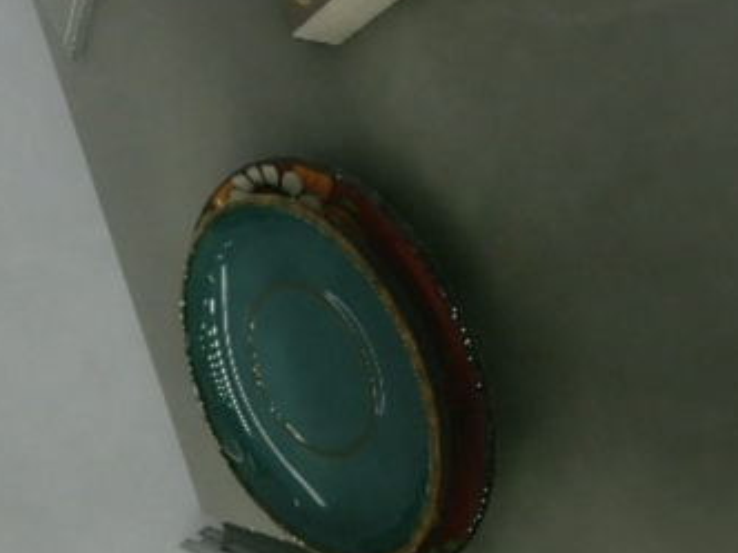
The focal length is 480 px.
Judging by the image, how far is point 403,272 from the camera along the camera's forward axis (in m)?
0.147

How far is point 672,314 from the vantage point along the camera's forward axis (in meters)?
0.119

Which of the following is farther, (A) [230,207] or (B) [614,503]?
(A) [230,207]

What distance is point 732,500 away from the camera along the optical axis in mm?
120

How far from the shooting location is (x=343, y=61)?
6.27 inches

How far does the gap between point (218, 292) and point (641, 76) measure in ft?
0.552

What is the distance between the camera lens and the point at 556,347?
0.450 ft

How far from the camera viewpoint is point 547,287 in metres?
0.135

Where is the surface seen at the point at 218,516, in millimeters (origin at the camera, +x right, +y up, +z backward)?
(-104, -160, -306)

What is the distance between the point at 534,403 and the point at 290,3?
13.7cm

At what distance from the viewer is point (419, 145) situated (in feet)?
0.489

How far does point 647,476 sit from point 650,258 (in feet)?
0.182

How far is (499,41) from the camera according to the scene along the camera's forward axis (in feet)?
0.419

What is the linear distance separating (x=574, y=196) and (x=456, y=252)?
0.036 metres

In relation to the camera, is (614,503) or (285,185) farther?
(285,185)

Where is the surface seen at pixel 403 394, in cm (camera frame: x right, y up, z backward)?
(0.8, -3.8, -15.5)

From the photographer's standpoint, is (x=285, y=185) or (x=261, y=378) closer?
(x=285, y=185)
